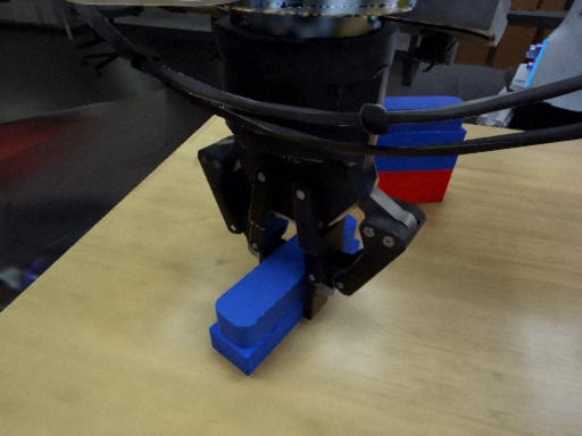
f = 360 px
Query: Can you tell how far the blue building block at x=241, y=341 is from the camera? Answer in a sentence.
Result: Along the camera's viewing axis, the blue building block at x=241, y=341 is 20.1 centimeters out.
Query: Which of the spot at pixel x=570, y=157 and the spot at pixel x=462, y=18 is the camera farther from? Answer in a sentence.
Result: Comparing the spot at pixel x=462, y=18 and the spot at pixel x=570, y=157, the more distant object is the spot at pixel x=570, y=157.
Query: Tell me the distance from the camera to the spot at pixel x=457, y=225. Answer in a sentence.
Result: The spot at pixel x=457, y=225 sits 33.5 centimeters from the camera.
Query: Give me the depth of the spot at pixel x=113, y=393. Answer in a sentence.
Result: The estimated depth of the spot at pixel x=113, y=393 from the camera is 20.6 centimeters.
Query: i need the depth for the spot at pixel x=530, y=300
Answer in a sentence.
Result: The z-distance from the camera to the spot at pixel x=530, y=300 is 26.8 centimeters.
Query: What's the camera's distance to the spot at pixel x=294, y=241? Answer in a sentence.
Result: The spot at pixel x=294, y=241 is at a depth of 24.7 centimeters.
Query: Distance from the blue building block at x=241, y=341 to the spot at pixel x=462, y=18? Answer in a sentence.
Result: Going straight from the spot at pixel x=462, y=18 to the blue building block at x=241, y=341 covers 19.5 centimeters.
